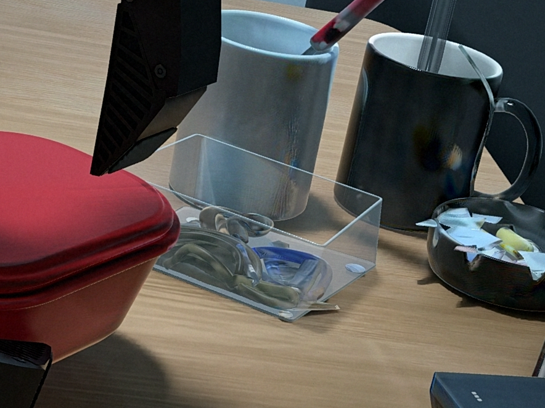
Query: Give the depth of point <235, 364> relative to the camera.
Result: 76 centimeters
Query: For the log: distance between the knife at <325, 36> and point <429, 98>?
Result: 7 centimeters
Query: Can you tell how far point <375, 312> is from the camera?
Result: 84 centimeters
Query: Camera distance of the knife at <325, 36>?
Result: 90 centimeters
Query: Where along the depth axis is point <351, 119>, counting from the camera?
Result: 96 centimeters
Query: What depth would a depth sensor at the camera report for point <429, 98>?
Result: 92 centimeters
